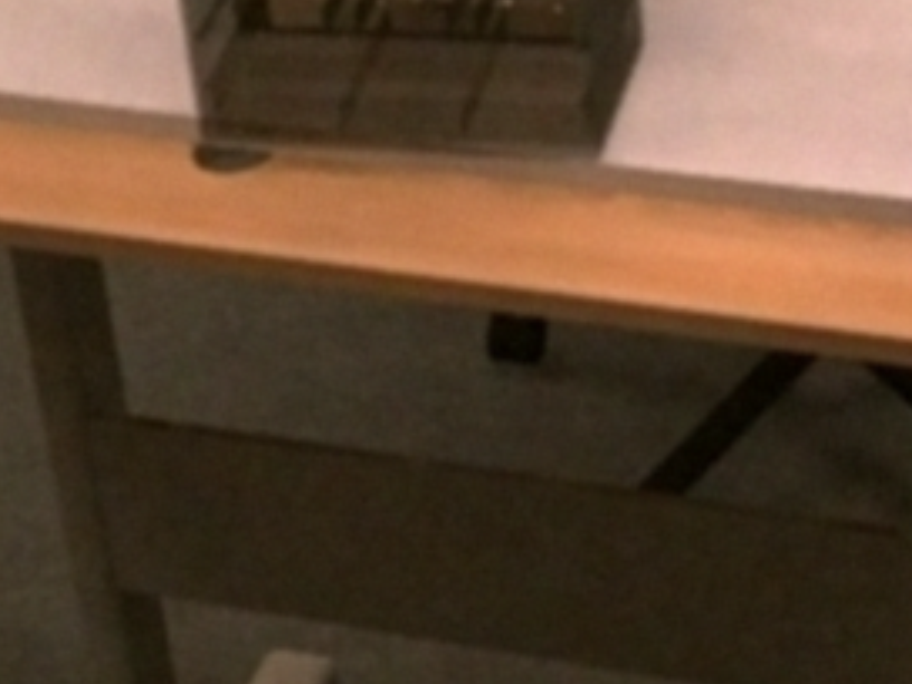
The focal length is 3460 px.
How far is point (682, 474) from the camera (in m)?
2.727
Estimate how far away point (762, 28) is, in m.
2.034
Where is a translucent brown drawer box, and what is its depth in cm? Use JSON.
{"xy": [279, 35], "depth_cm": 192.0}
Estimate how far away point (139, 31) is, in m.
2.087
